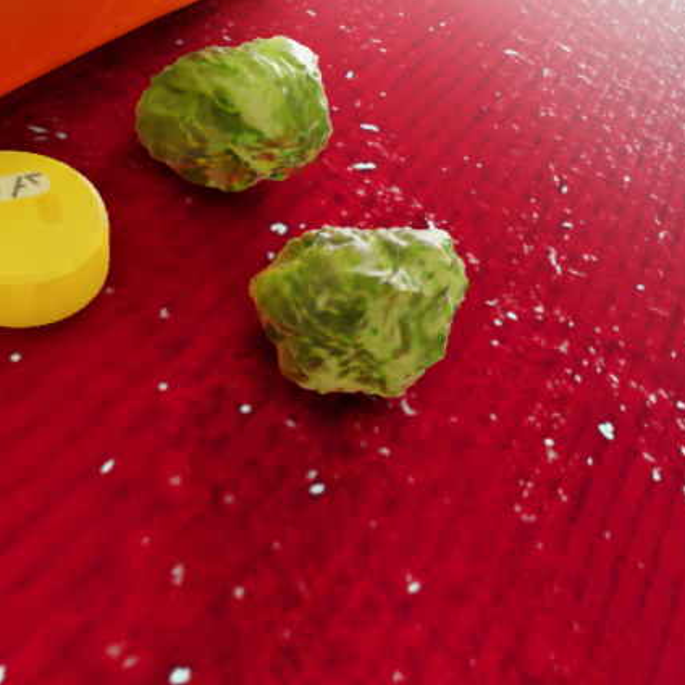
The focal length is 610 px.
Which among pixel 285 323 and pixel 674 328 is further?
pixel 674 328

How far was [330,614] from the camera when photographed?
9.5 cm

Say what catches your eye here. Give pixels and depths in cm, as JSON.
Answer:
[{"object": "yellow bottle cap", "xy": [23, 209], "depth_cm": 9.9}]

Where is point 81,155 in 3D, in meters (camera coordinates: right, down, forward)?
(-0.056, -0.040, 0.127)

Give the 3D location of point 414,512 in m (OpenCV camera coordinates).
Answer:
(0.013, 0.031, 0.109)

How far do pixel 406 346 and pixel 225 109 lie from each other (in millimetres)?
59

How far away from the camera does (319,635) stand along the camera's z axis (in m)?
0.092

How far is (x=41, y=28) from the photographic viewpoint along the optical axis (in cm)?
11.1

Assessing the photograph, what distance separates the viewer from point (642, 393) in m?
0.146

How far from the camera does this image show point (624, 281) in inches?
6.53

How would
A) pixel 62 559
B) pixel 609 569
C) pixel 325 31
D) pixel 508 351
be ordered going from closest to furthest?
pixel 62 559
pixel 609 569
pixel 508 351
pixel 325 31

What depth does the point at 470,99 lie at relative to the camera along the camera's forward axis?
0.189 meters

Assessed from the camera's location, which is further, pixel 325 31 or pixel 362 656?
pixel 325 31

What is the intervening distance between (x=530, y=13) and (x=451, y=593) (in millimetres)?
214

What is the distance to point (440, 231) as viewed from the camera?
11.4 cm

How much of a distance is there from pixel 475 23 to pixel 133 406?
18.4 cm

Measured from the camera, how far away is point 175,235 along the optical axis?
12.4 cm

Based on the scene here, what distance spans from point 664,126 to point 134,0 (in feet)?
0.579
